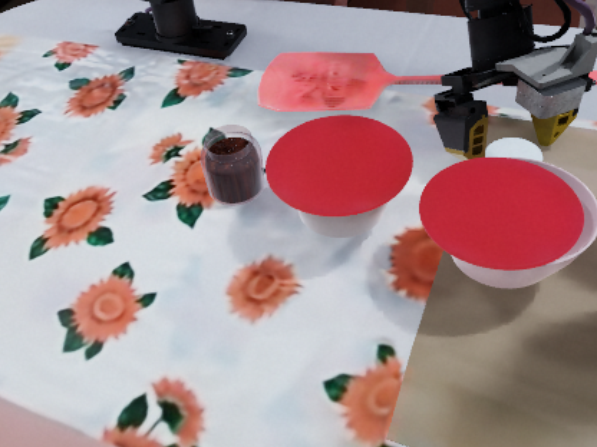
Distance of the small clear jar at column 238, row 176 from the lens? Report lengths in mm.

612

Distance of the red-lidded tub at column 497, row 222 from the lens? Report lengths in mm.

500

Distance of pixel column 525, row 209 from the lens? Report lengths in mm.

508

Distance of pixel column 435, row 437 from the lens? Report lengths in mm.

458

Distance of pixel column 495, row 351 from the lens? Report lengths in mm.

508

